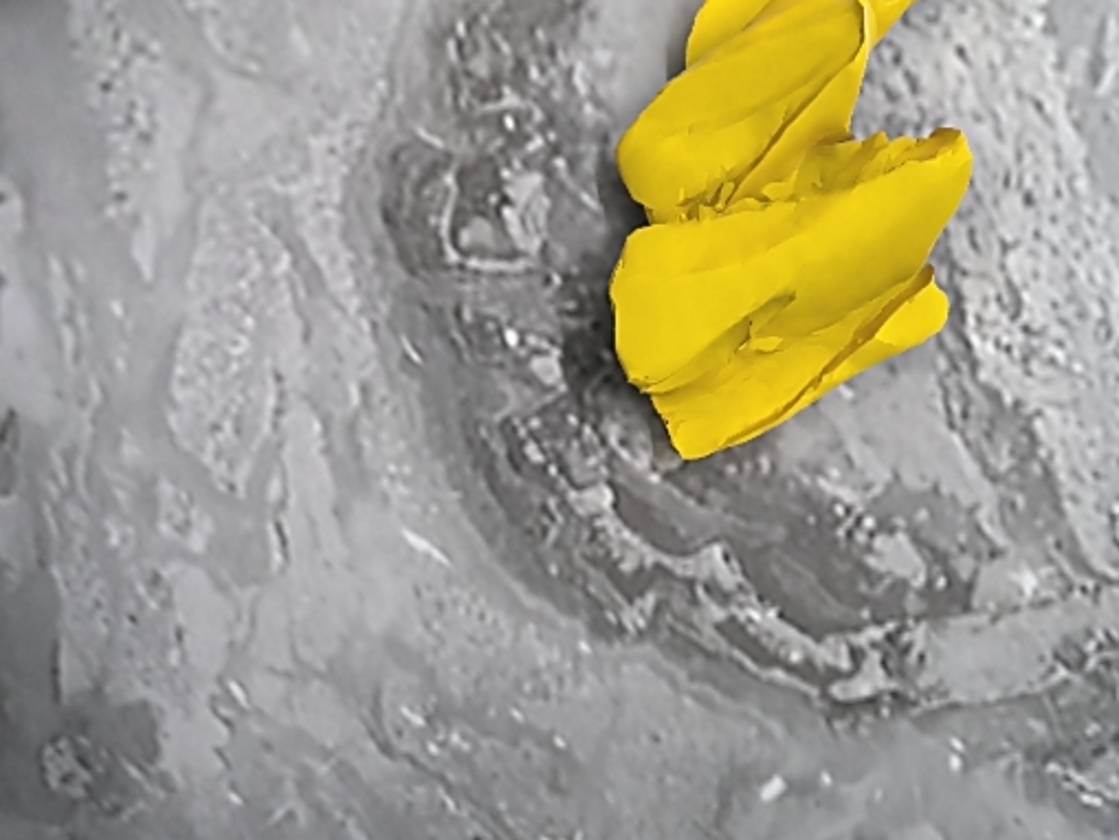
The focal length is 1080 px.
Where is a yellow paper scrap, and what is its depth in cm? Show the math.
Location: (739, 245)
Opposite edges: (655, 96), (973, 156)
Size in pixels = √((973 - 655)² + (156 - 96)²) = 324 px
True size ≈ 4.2 cm
Depth = focal length × true size / size in pixels = 1080 × 4.2 / 324 = 14.0 cm
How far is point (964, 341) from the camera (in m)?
0.15
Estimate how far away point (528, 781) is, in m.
0.16
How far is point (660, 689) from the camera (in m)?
0.15
